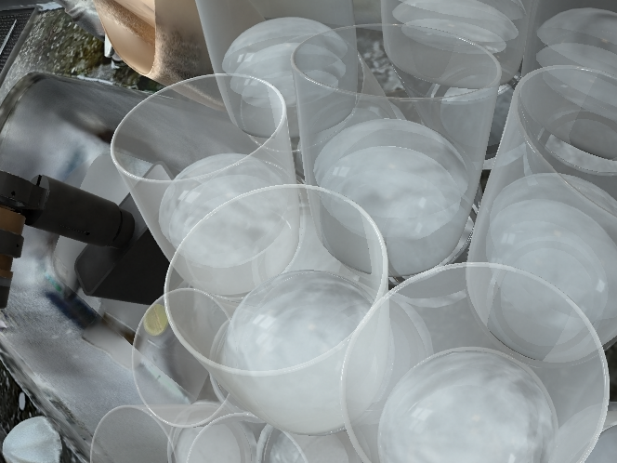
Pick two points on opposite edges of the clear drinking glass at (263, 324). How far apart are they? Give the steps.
Actual span ≈ 8.8 cm
Edges: (237, 401), (311, 185)
Span in the image = √((311 - 237)² + (401 - 185)²) = 228 px
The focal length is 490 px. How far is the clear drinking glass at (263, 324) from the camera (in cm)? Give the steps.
Depth = focal length · actual span / span in the image = 490 · 8.8 / 228 = 18.9 cm
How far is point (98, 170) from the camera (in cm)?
76.5
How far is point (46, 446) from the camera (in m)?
0.42
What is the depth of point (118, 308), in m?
0.68
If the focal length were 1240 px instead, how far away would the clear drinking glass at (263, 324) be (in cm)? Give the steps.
Depth = focal length · actual span / span in the image = 1240 · 8.8 / 228 = 47.9 cm
